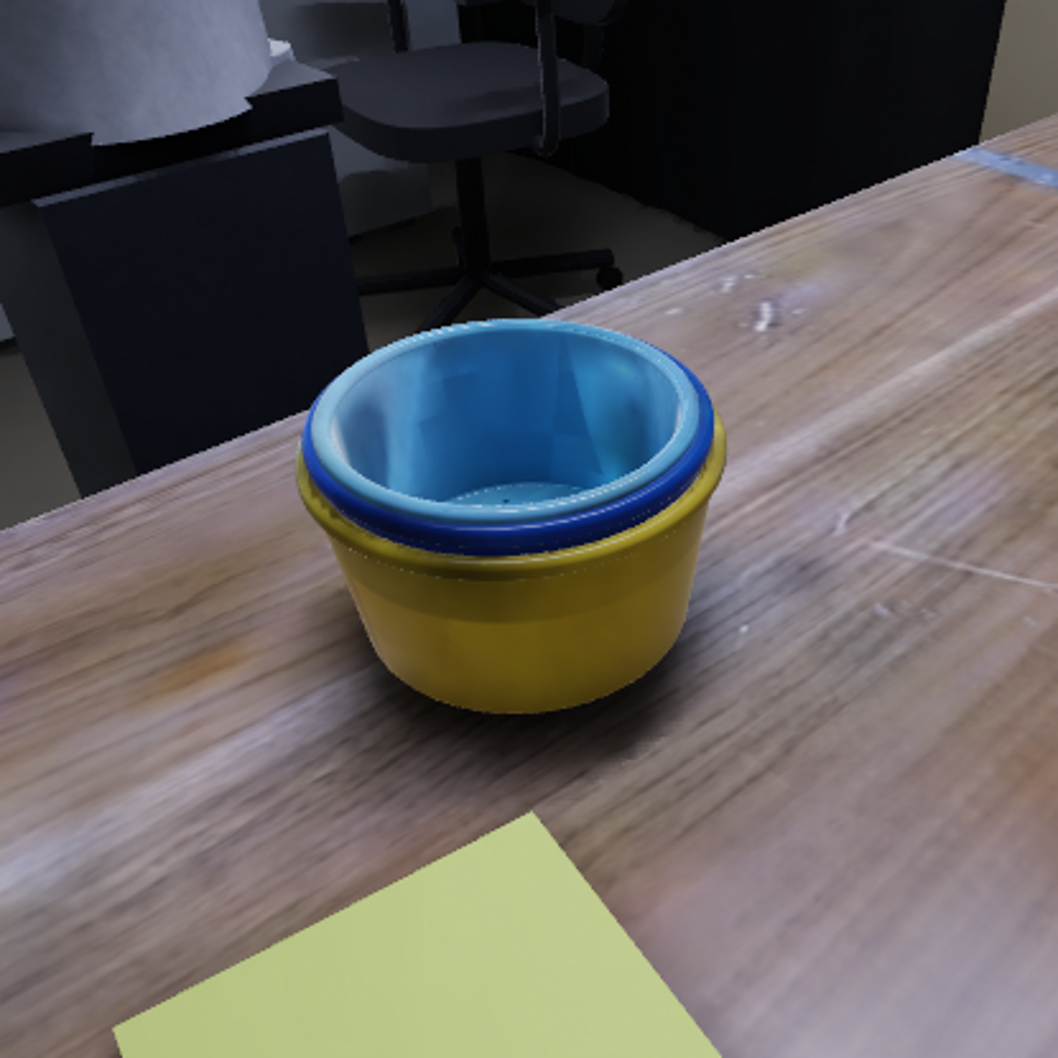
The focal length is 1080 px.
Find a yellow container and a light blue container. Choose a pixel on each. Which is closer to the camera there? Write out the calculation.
Yellow container: pixel (633, 590), depth ≈ 21.0 cm
Light blue container: pixel (506, 396), depth ≈ 25.5 cm
Depths: 21.0 < 25.5
Closer: yellow container
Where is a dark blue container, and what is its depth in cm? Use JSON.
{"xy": [470, 539], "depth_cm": 19.1}
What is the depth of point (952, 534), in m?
0.28
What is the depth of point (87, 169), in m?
0.47
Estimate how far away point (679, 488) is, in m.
0.20
